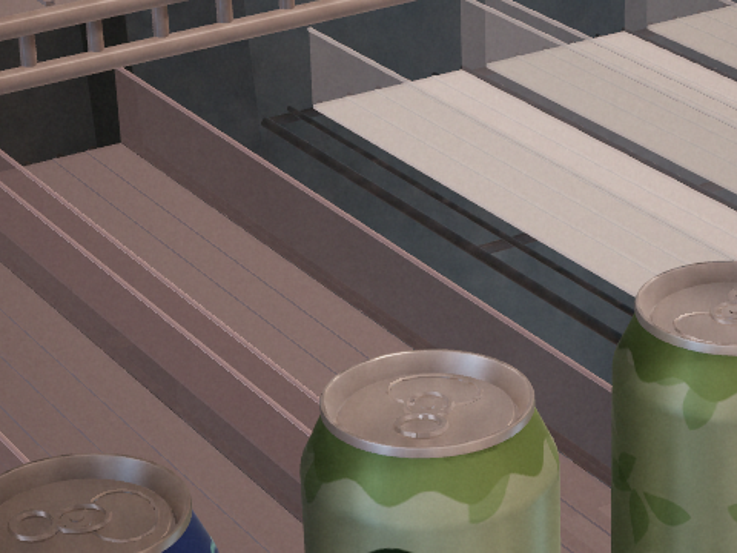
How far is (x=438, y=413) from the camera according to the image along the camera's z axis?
0.638 metres

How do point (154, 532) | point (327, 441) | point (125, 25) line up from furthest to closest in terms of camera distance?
1. point (125, 25)
2. point (327, 441)
3. point (154, 532)

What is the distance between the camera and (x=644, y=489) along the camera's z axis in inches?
26.98

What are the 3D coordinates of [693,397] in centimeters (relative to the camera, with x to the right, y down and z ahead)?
(8.5, 3.1, 66.5)

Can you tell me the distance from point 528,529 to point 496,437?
2.7 cm

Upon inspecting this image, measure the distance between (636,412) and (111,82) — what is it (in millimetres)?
544

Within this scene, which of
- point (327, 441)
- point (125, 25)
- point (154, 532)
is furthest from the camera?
point (125, 25)

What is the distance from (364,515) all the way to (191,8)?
0.569m

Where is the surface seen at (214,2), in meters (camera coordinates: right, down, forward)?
(-0.070, -0.124, 1.163)

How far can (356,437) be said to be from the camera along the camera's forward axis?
2.049 feet

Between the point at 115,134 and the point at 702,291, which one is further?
the point at 115,134

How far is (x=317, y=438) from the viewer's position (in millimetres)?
642

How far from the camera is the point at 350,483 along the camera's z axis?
62.7 cm

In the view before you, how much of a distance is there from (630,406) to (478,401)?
0.177ft

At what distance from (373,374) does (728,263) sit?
0.112 metres

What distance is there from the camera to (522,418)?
630mm

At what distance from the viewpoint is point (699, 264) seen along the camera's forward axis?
0.707 meters

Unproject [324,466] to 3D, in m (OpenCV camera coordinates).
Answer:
(-0.011, 0.047, 0.634)

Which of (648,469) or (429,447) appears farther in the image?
(648,469)

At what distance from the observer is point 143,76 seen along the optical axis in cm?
115.3

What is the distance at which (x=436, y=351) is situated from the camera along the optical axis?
665 mm

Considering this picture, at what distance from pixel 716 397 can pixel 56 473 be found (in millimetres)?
172

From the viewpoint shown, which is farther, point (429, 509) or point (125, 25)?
point (125, 25)
